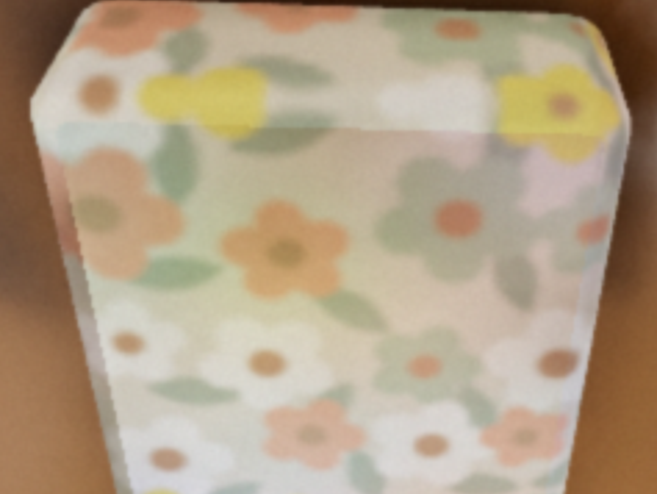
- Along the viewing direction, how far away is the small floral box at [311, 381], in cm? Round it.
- 11 cm.
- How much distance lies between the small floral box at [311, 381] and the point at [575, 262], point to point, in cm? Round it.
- 3 cm.
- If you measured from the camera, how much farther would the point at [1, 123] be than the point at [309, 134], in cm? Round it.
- 3 cm.
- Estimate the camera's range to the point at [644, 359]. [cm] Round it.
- 13 cm.
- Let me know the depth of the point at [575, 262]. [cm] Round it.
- 10 cm.
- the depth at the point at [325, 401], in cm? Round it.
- 11 cm.
